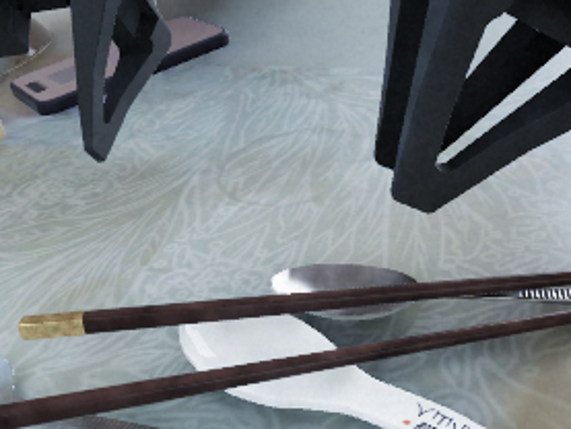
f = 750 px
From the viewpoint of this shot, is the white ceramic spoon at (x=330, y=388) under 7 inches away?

No

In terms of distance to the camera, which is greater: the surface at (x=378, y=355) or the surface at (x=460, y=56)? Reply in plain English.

Probably the surface at (x=378, y=355).

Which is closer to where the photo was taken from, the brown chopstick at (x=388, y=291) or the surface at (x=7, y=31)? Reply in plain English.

Looks like the brown chopstick at (x=388, y=291).

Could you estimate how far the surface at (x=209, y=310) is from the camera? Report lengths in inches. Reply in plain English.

It's about 9.9 inches away.

